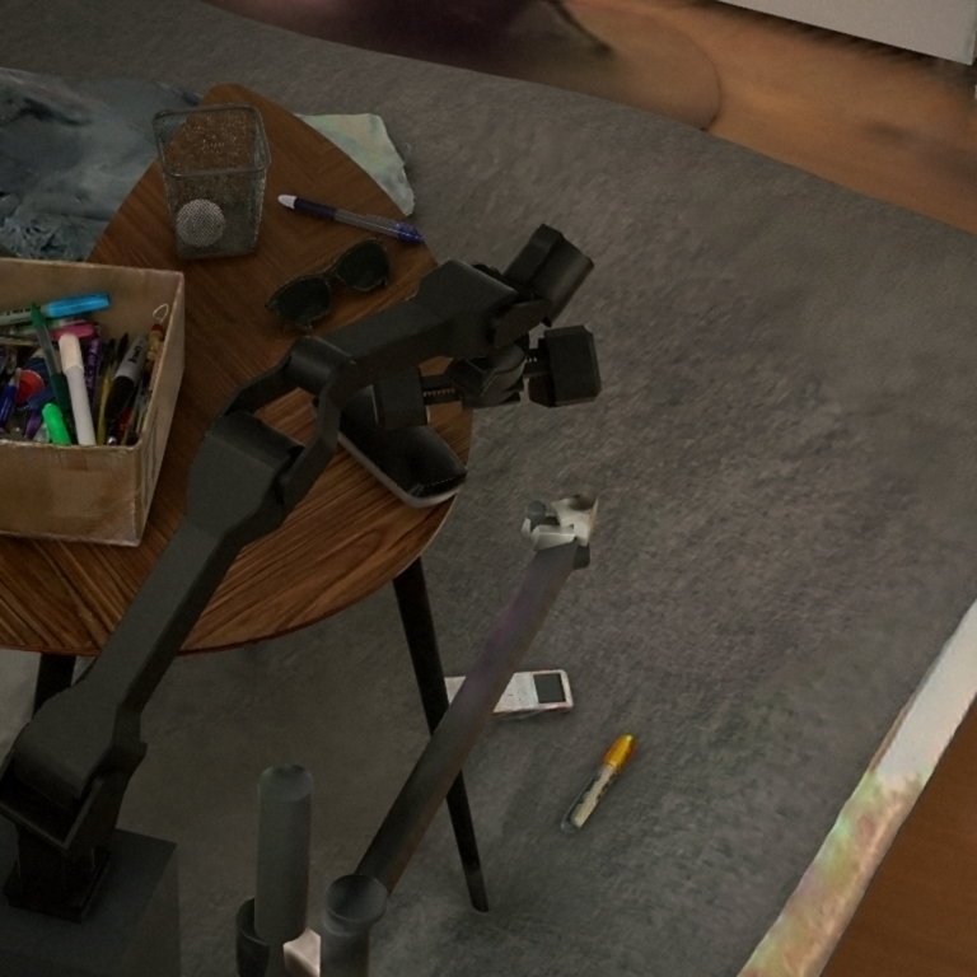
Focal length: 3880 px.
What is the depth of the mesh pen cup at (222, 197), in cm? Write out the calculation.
Physical size ≈ 13.6 cm
Opposite edges: (203, 105), (234, 255)
Size in pixels = √((234 − 203)² + (255 − 105)²) = 153 px
Depth = focal length × physical size / size in pixels = 3880 × 13.6 / 153 = 344.9 cm
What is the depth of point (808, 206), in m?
4.413
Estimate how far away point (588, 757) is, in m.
3.730
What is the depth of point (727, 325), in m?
4.222
